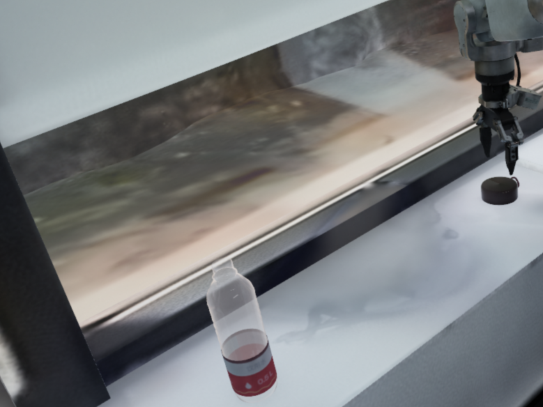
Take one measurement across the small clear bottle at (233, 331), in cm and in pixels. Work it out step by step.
Physical size ≈ 6.0 cm
Opposite edges: (217, 336), (262, 323)
Size in the image = sqrt((262 - 217)^2 + (336 - 323)^2) = 47 px
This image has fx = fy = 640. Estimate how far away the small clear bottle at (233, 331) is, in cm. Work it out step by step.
Distance = focal length * physical size / size in the image = 640 * 6.0 / 47 = 81.7 cm
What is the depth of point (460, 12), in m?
1.07
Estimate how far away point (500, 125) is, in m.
1.14
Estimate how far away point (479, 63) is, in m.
1.11
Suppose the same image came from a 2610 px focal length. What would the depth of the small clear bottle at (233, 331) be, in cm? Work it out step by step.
Distance = focal length * physical size / size in the image = 2610 * 6.0 / 47 = 333.2 cm
